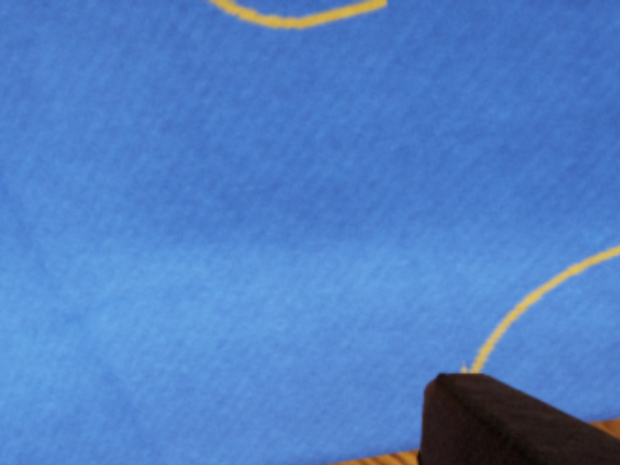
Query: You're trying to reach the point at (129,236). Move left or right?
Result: Left
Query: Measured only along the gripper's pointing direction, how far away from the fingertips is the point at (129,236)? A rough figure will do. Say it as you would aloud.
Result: Fourteen centimetres
